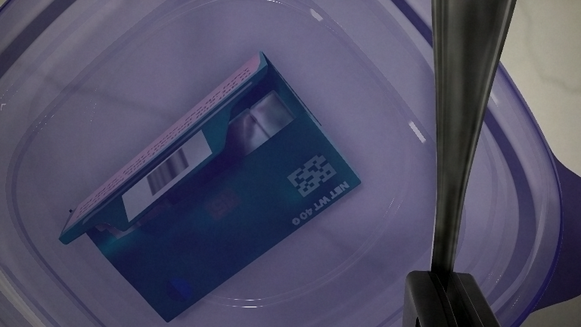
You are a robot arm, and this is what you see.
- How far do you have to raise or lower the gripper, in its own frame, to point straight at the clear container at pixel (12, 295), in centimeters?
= down 1.9
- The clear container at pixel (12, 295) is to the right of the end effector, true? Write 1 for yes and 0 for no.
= 0
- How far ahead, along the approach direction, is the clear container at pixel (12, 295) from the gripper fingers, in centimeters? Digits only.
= 4.2
